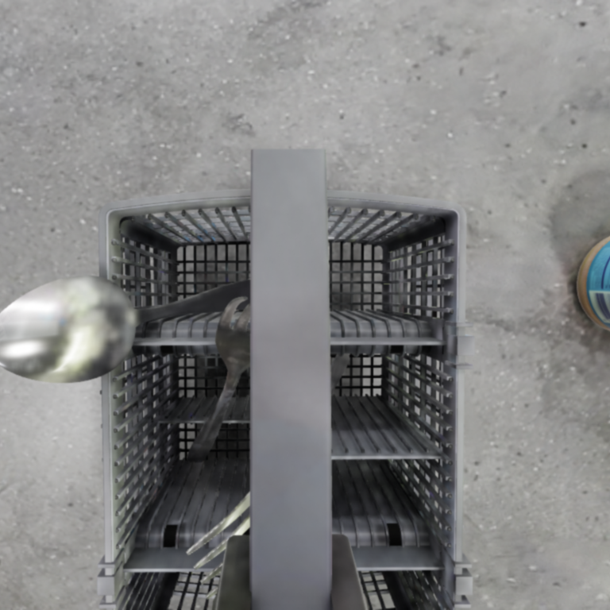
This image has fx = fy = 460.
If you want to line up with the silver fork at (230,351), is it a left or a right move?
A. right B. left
B. left

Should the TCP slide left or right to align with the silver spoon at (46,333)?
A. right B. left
B. left

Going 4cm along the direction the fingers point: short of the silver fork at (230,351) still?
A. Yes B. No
A. Yes

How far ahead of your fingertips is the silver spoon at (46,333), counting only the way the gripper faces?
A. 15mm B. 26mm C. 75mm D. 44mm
D. 44mm

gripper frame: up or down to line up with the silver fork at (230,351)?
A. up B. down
A. up

